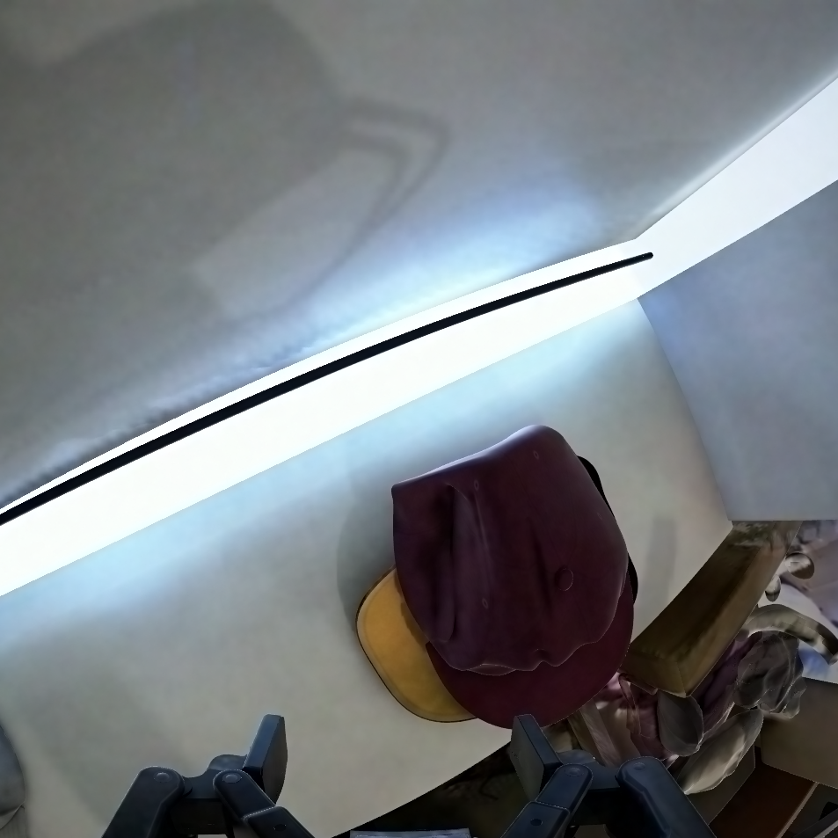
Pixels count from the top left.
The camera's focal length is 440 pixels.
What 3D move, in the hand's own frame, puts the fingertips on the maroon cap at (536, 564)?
Looks like 6.7cm right, 6.0cm up and 4.1cm forward.
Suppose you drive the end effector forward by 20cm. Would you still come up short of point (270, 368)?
No.
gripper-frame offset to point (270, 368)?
It's 8.4cm left, 17.5cm up and 11.5cm forward in the gripper's frame.
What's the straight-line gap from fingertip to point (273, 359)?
Distance is 21.5cm.
